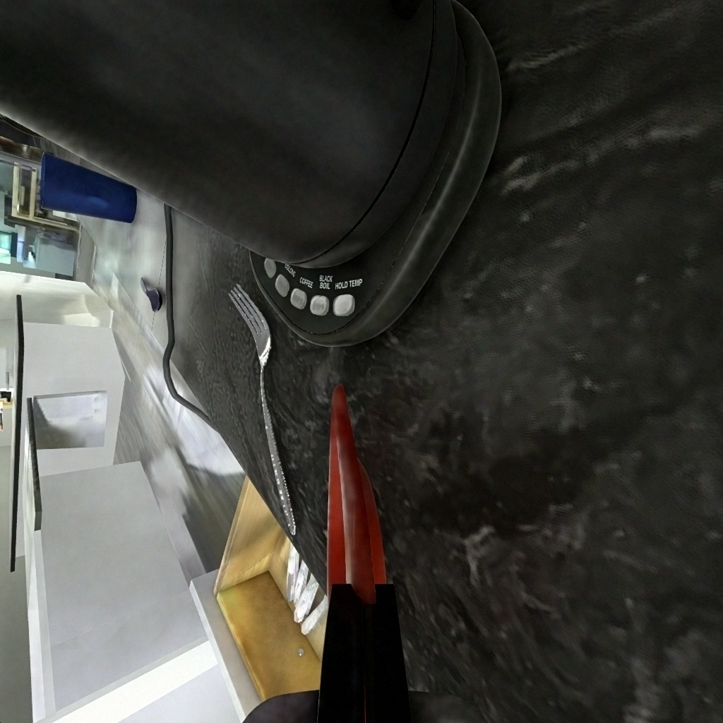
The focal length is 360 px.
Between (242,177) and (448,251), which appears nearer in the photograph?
(242,177)

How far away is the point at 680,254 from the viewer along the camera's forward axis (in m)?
0.12

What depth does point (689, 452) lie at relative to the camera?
115mm

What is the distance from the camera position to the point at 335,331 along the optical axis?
195mm

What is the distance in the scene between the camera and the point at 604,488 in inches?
5.18

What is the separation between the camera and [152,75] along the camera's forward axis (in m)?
0.10

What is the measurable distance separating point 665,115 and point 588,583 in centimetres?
16.6

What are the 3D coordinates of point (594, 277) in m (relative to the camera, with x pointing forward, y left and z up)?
(0.134, -0.087, 0.031)

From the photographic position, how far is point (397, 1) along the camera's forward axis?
0.12m

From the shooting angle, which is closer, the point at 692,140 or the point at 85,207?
the point at 692,140

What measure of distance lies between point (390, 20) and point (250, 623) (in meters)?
0.63

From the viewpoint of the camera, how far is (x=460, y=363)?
17.3 centimetres

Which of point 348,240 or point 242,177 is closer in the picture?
point 242,177

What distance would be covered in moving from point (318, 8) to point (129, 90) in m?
0.06

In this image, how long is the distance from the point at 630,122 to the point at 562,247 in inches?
1.77

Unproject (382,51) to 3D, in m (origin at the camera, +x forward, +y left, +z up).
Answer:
(0.118, -0.007, 0.101)

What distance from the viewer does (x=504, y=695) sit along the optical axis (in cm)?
15.6
